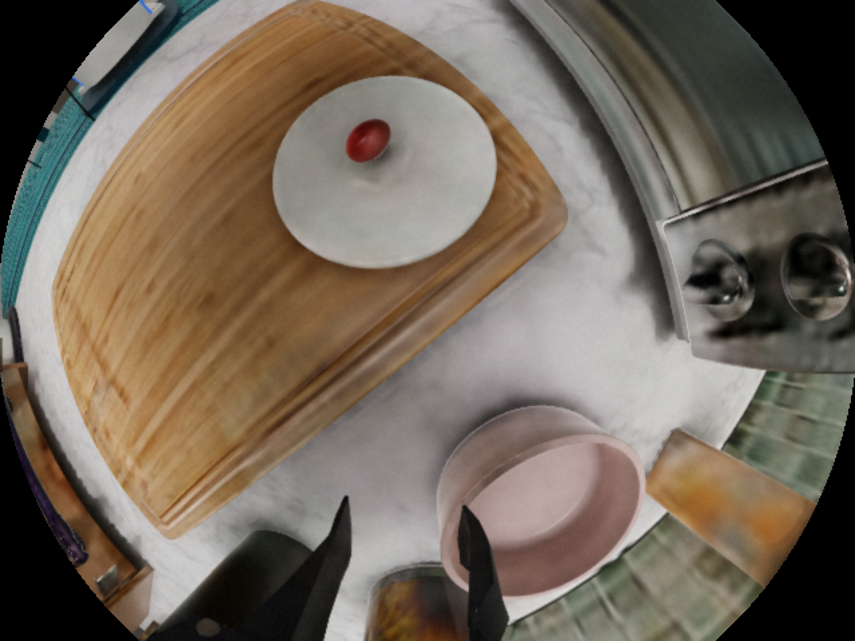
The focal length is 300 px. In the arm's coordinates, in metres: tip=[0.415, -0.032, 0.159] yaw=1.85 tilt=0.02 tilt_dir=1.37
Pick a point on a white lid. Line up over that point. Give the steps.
White lid: at (360, 178)
Spot straight below the gripper: (412, 438)
Error right in the image ~ -0.024 m
Error up in the image ~ 0.133 m
Image right, in the arm's axes = (cos(yaw), sin(yaw)) = (cos(1.85), sin(1.85)) = (-0.276, 0.961)
Image up, in the arm's axes = (-sin(yaw), cos(yaw)) = (-0.961, -0.276)
Move = error right * image right + error up * image up = -0.024 * (-0.276, 0.961) + 0.133 * (-0.961, -0.276) = (-0.121, -0.060) m
Target = tip + move = (0.415, -0.032) + (-0.121, -0.060) = (0.294, -0.092) m
Length of the move = sqrt((-0.121)**2 + (-0.060)**2) = 0.135 m
Lined up already (within 0.02 m)? 0.135 >= 0.02, so no
